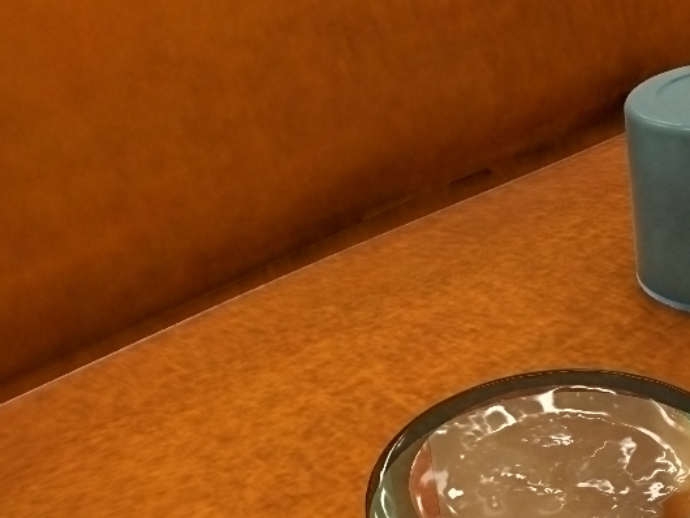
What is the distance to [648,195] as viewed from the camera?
0.519 meters

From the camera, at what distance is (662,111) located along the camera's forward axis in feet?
1.670

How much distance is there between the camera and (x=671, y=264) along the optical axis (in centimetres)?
52.3

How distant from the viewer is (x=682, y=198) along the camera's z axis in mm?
504

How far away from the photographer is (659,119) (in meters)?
0.502

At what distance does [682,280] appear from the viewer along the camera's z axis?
0.522 meters

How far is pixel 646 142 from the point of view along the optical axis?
1.667ft

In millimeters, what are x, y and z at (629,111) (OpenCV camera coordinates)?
(116, -60, 519)

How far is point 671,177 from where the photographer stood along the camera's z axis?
0.504 metres

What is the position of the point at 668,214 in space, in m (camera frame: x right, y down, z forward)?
(0.131, -0.018, 0.513)

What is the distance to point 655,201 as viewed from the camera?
516 millimetres

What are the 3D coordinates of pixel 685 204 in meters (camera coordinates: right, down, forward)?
(0.135, -0.022, 0.505)
